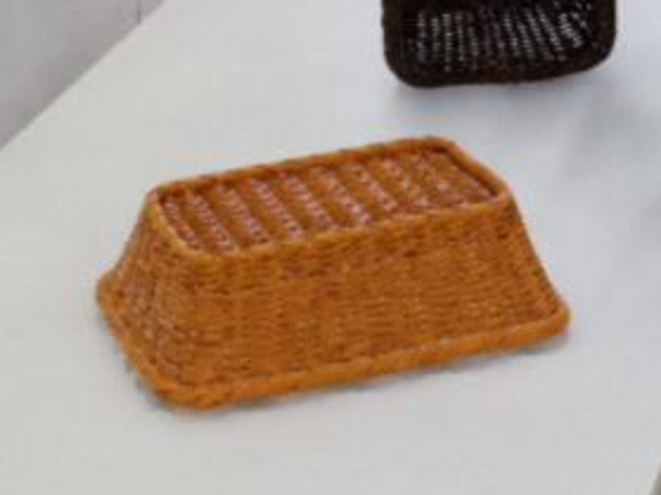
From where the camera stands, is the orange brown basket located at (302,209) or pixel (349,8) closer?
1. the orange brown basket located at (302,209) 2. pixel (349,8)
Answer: 1
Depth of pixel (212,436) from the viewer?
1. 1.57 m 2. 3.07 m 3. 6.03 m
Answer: 1
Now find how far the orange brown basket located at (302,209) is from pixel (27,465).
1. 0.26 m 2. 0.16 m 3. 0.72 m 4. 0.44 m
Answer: 1
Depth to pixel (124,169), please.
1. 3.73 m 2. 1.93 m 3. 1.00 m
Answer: 2
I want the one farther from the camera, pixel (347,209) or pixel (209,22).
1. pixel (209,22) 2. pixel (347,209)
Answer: 1
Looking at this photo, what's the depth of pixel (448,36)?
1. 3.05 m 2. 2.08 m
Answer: 2
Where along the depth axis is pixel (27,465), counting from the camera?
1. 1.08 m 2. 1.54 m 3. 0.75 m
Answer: 2
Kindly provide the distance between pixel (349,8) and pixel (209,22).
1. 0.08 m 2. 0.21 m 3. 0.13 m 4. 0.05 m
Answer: 3
